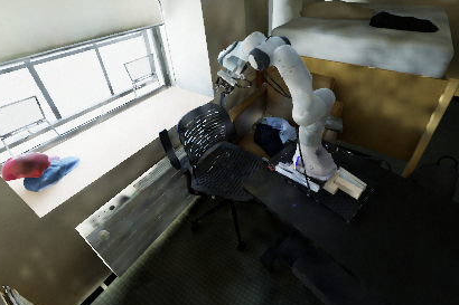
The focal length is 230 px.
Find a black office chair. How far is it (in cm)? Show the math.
Pixel: (223, 175)
Edge pixels: (196, 107), (245, 249)
Size in the image = √((245 − 196)² + (249 − 107)²) = 150 px
True size ≈ 105.0 cm
Distance = focal length × true size / size in the image = 230 × 105.0 / 150 = 161.0 cm
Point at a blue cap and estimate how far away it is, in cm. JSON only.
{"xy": [44, 179], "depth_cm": 115.8}
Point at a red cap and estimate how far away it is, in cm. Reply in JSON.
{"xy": [20, 169], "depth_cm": 110.9}
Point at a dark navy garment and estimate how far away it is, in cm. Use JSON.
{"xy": [268, 142], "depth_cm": 183.4}
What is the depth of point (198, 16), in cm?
158.0
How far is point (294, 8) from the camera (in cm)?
291.9
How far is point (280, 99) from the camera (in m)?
2.114
